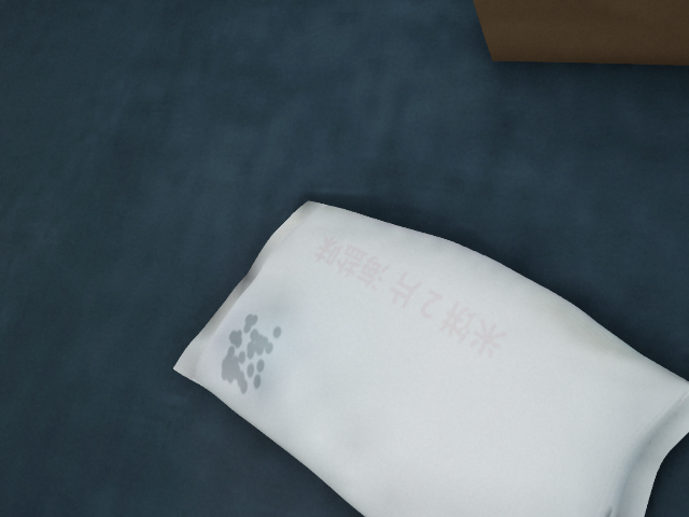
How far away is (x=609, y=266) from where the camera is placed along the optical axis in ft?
0.963

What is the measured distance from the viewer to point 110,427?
13.78 inches

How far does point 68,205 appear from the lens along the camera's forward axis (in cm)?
39.8

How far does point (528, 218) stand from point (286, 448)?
4.88 inches

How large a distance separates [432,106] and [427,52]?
0.086 ft

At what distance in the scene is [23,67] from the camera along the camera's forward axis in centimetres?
44.1

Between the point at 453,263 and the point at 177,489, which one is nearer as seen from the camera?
the point at 453,263

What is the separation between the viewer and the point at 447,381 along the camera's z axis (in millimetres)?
263

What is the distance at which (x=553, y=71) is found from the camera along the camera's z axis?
32.6cm

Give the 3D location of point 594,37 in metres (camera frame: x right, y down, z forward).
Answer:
(0.093, -0.082, 0.303)

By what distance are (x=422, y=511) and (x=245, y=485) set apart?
9.0 cm

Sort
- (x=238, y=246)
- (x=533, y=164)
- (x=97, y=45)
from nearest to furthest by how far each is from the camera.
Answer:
(x=533, y=164), (x=238, y=246), (x=97, y=45)

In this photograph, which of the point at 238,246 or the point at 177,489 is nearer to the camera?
the point at 177,489

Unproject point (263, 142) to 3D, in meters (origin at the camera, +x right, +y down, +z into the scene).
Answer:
(-0.036, -0.052, 0.367)

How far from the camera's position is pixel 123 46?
418mm

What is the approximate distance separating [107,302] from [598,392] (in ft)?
0.728

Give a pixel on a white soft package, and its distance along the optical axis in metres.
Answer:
(378, 330), 0.277 metres

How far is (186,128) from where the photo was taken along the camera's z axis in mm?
386
